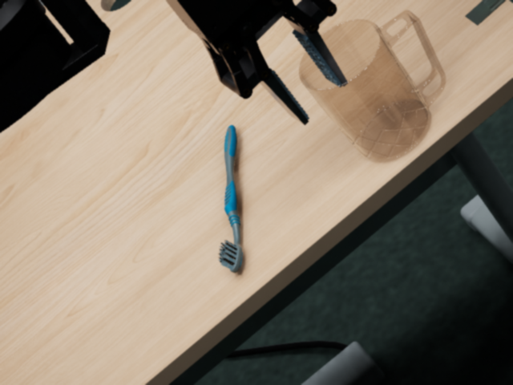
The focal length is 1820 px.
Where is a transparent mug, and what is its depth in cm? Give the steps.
Location: (361, 51)
Edge pixels: (339, 23), (426, 135)
Size in the image = √((426 - 339)² + (135 - 23)²) = 142 px
Real size ≈ 11.9 cm
Depth = focal length × real size / size in the image = 1820 × 11.9 / 142 = 152.5 cm
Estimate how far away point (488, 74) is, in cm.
153.7
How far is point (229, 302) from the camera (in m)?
1.52
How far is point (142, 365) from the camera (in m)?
1.53
